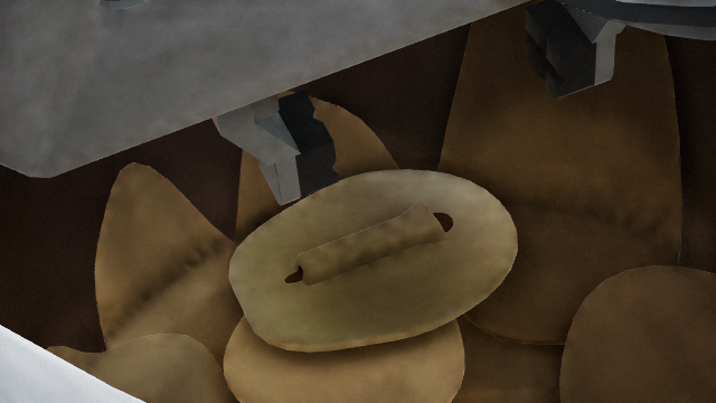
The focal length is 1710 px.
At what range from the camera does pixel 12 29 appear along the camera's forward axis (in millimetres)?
299

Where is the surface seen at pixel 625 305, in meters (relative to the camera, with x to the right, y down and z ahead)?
(0.074, 0.029, 0.472)

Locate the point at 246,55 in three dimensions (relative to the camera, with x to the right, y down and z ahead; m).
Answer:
(-0.022, -0.029, 0.335)

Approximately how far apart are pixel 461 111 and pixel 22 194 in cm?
13.1

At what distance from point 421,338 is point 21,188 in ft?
0.37

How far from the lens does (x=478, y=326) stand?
0.49 meters

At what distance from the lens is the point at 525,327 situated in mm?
483

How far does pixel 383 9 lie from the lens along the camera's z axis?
1.122ft

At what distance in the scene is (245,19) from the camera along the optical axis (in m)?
0.33

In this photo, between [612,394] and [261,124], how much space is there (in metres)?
0.14

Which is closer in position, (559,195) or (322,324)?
(322,324)

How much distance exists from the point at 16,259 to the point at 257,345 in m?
0.07

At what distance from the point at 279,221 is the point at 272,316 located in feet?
0.13

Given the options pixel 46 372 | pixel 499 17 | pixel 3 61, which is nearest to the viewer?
pixel 46 372

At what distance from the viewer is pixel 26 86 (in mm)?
313

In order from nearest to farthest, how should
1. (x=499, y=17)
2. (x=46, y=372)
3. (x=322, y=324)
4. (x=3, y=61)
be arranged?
(x=46, y=372), (x=3, y=61), (x=322, y=324), (x=499, y=17)

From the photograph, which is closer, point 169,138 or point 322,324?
point 322,324

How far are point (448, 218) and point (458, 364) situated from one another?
0.05m

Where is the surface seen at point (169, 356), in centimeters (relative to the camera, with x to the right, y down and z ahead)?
(-5.1, 4.2, 46.1)

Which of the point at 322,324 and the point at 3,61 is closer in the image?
the point at 3,61

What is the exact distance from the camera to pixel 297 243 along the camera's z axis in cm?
48.0

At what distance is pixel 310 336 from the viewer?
17.73 inches

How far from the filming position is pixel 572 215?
500 mm
